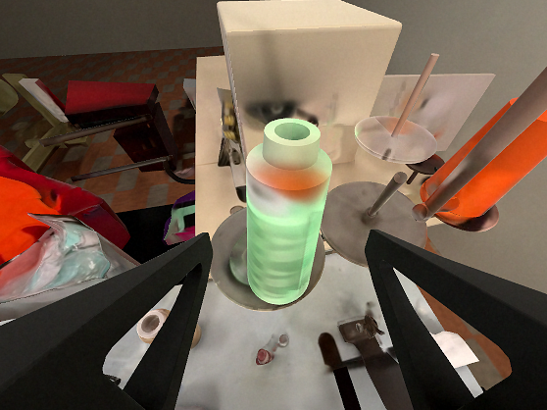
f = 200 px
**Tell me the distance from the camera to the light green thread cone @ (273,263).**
Relative to the camera, the light green thread cone @ (273,263) sits at a depth of 116mm.

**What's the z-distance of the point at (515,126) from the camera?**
In this image, the depth of the point at (515,126) is roughly 107mm.

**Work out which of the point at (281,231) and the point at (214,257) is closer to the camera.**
Comparing the point at (281,231) and the point at (214,257), the smaller distance from the camera belongs to the point at (281,231).

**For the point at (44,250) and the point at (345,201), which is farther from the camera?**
For the point at (44,250) versus the point at (345,201), the deeper object is the point at (44,250).

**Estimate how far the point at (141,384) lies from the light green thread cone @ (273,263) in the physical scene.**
The point at (141,384) lies at a distance from the light green thread cone @ (273,263) of about 72mm.

